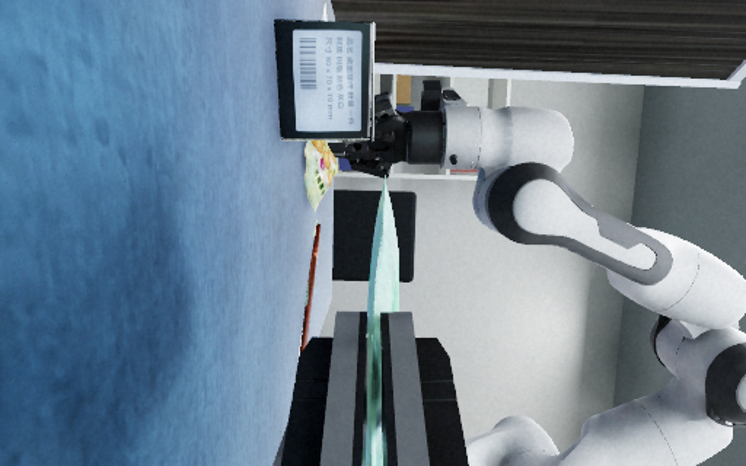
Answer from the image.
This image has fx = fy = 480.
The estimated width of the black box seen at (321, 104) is 8.4 centimetres.
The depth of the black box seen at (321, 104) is 42.6 centimetres.
